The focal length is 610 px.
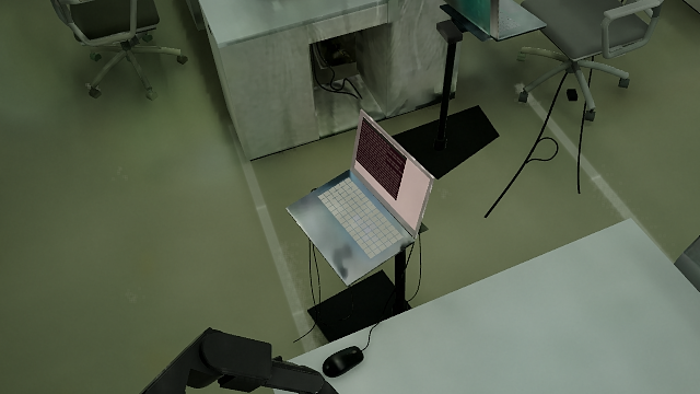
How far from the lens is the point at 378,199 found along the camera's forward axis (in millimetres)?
1755

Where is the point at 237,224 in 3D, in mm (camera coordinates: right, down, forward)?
(-538, 134, 2902)

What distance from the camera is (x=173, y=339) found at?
2534 millimetres

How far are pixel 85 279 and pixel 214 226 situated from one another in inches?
24.35

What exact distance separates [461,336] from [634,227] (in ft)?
2.244

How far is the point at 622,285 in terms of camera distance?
5.788ft

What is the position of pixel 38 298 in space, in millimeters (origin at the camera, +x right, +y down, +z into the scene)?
(-1383, 450, 2691)

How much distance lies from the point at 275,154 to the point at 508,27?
137.3cm

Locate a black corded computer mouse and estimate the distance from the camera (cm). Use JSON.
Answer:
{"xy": [352, 359], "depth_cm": 162.2}

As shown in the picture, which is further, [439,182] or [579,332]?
[439,182]

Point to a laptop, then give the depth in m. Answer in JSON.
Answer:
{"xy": [334, 206], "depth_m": 1.768}

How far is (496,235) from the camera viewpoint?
2798 mm

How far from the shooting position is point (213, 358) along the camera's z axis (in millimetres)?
1232

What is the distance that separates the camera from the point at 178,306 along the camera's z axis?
2.632m

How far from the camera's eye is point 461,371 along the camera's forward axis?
63.77 inches

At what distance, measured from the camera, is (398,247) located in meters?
1.660

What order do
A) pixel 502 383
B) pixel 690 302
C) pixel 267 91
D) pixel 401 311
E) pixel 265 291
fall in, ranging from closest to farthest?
pixel 502 383, pixel 690 302, pixel 401 311, pixel 265 291, pixel 267 91

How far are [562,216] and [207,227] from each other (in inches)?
66.48

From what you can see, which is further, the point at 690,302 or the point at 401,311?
the point at 401,311
